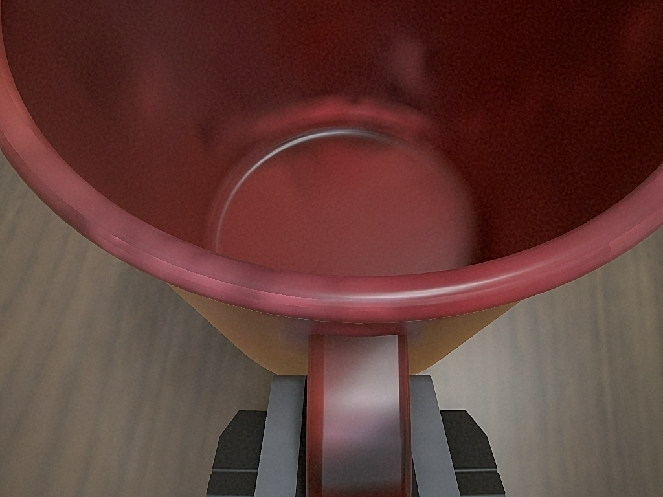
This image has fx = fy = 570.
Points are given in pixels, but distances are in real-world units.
The segment joining pixel (194, 0) and pixel (140, 241) has a length of 7.4 cm.
Comparing how far pixel (28, 265) and pixel (269, 461) are from the camera, the farther is pixel (28, 265).
Measured in 3D, the distance from pixel (654, 301) to pixel (269, 461) is 14.5 cm.
From where the picture was taken, pixel (140, 241) is about 5.1 cm away.
In this image, the depth of pixel (322, 103) is roughly 15.1 cm.
